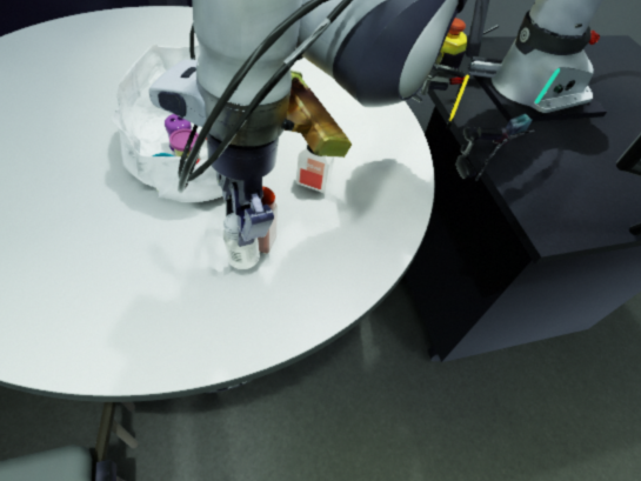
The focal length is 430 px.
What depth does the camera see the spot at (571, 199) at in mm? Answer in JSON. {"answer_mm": 756}
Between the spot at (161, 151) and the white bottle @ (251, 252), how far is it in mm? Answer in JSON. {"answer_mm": 319}
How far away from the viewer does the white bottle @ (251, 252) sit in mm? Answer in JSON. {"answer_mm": 598}
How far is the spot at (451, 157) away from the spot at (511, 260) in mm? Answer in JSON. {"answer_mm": 319}
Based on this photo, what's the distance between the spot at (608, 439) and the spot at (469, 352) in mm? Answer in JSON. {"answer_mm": 524}
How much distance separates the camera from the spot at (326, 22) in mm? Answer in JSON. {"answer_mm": 326}
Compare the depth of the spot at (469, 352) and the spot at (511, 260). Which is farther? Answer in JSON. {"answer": "spot at (469, 352)"}
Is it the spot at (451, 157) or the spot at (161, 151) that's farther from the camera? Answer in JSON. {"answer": "spot at (451, 157)"}
